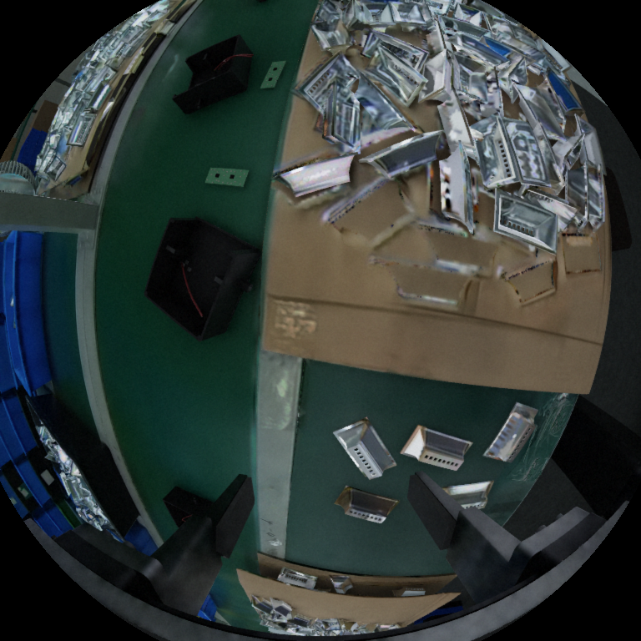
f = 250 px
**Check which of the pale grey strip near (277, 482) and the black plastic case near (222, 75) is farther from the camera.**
pale grey strip

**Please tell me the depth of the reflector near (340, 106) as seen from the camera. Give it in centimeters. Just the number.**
15.4

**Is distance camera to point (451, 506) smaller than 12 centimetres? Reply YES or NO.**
YES

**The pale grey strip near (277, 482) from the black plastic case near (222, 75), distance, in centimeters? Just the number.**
43.2

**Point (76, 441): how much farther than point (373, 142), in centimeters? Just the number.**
12.3

